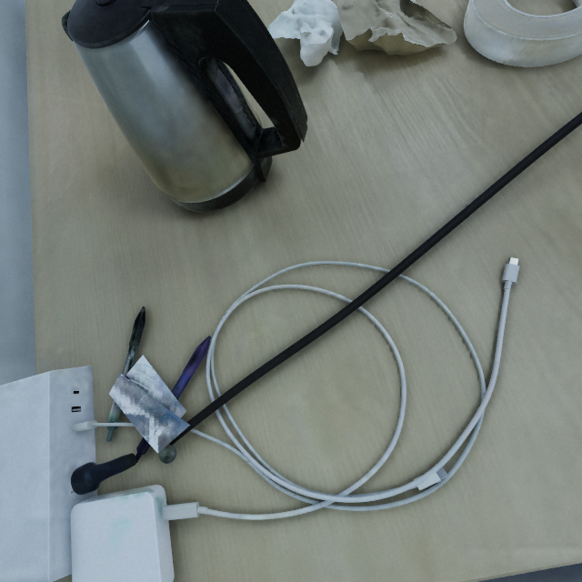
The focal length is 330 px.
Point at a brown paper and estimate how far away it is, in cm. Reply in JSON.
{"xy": [379, 17], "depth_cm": 38.6}
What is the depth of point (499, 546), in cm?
24.1
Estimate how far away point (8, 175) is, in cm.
58.5
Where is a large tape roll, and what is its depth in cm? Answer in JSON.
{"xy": [522, 34], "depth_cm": 31.5}
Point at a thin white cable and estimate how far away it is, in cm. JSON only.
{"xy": [443, 476], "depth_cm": 25.4}
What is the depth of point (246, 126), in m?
0.315
